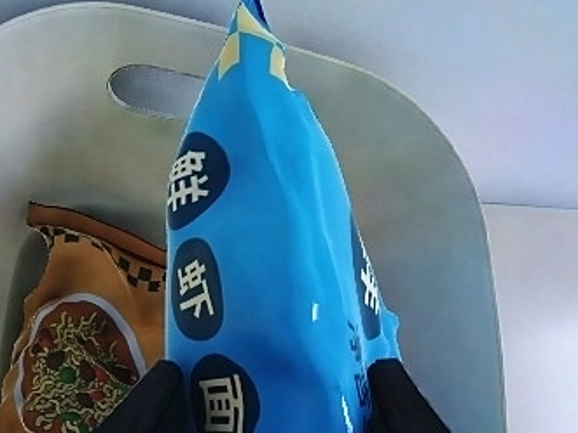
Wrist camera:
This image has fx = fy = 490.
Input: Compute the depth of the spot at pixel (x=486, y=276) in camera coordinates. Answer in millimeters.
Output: 155 mm
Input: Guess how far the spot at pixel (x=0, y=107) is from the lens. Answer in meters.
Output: 0.139 m
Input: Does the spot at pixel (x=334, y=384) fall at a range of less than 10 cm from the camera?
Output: yes
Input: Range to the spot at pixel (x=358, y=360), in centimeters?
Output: 7.0 cm
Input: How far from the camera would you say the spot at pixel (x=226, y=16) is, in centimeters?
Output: 15.5 cm
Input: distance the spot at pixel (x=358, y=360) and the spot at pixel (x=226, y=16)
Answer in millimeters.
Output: 126 mm
